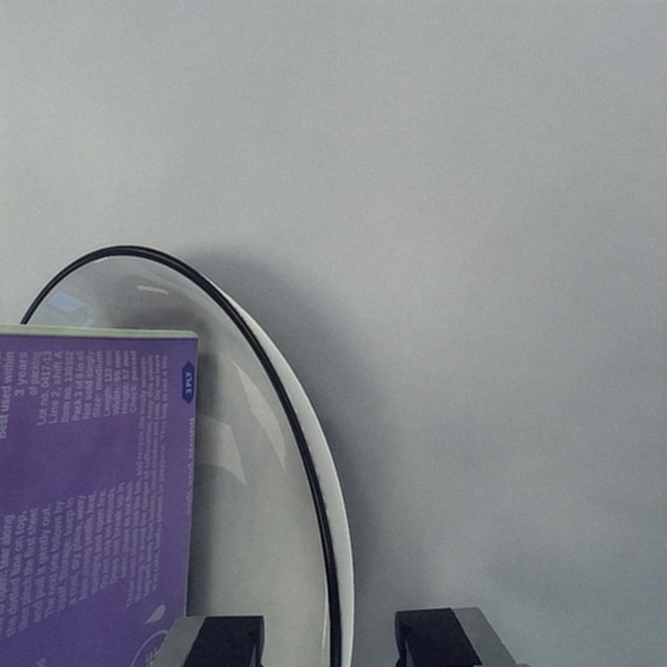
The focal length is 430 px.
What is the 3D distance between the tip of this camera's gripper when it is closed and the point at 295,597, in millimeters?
45

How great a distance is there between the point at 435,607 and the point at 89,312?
15.6cm

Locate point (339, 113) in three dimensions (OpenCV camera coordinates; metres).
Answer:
(0.002, -0.068, 0.132)

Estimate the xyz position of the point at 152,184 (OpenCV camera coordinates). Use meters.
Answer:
(-0.078, -0.064, 0.184)

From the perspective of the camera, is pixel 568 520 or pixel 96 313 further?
pixel 96 313

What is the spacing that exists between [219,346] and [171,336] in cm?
1.8

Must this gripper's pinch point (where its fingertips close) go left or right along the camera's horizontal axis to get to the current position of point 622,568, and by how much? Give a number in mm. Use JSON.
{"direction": "right", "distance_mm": 59}

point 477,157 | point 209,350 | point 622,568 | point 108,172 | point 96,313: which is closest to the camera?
point 622,568

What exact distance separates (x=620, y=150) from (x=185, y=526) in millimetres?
147

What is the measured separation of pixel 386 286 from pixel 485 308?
28mm

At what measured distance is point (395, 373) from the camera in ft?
0.382

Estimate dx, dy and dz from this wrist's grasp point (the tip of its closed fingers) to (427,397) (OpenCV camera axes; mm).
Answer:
(25, -41, 33)

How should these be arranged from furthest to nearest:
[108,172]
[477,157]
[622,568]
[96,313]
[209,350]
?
1. [108,172]
2. [96,313]
3. [209,350]
4. [477,157]
5. [622,568]

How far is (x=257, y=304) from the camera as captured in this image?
14.6 cm

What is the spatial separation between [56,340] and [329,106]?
0.102 m

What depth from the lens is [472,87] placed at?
0.109 metres

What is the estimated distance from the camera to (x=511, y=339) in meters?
0.101

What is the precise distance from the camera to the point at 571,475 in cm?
9.2

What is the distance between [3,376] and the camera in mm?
88

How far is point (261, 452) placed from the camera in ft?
0.420

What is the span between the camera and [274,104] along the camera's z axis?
0.147m

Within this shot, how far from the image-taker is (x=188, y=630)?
69 mm

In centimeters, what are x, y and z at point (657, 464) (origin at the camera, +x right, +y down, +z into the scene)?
(6.4, 2.6, 8.4)

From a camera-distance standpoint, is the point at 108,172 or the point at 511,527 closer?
the point at 511,527

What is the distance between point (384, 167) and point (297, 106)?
0.140 ft

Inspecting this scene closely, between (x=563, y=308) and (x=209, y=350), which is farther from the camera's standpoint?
(x=209, y=350)
